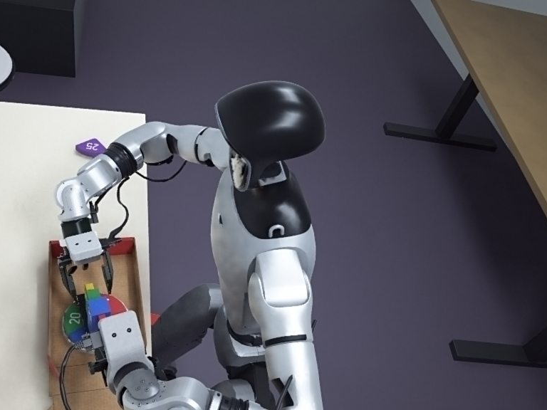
Prompt: In this picture, how far from the camera is the purple slice at pixel (94, 145)?
Response: 1.22m.

Prompt: Which is closer to the camera if you compare point (174, 147) and point (444, 287)?
Response: Point (174, 147).

Prompt: The green slice at pixel (71, 316) or point (179, 107): which one is farther away from the camera?
Response: Point (179, 107).

Prompt: Judge whether point (322, 212) lies more than 2m away from the camera. Answer yes or no.
Response: Yes.

